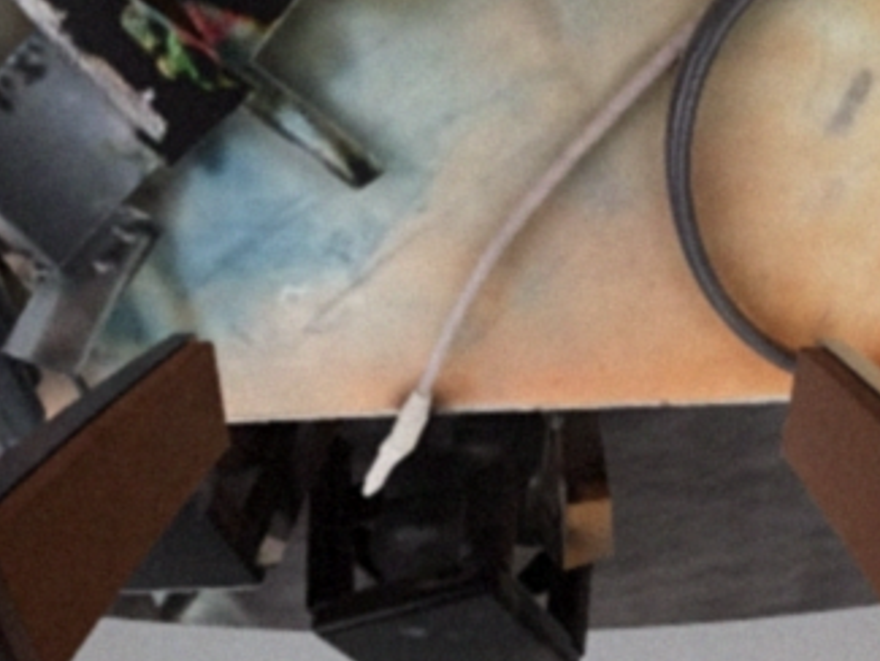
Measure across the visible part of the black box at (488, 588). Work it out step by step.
Actual size ≈ 47.8 cm
Edge pixels: (306, 555), (589, 607)
Apparent size = √((589 − 306)² + (607 − 555)²) = 288 px
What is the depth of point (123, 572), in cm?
6.0
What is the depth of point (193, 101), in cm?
12.9
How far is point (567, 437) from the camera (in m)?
1.06
